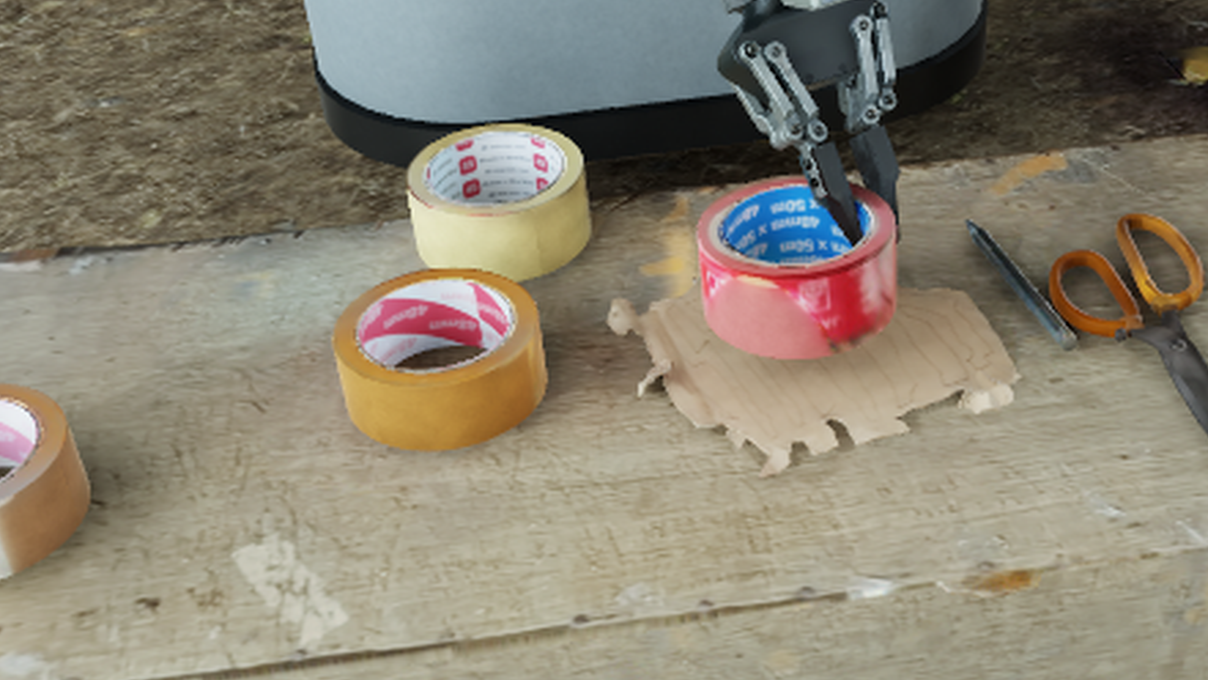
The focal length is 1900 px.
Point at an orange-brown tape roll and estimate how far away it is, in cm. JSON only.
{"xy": [406, 308], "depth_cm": 99.9}
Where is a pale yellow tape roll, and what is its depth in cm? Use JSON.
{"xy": [538, 196], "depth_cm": 105.1}
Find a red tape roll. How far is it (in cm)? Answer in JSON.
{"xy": [814, 281], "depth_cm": 93.4}
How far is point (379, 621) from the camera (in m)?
0.863
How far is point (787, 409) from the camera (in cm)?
96.3
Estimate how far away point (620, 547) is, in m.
0.896
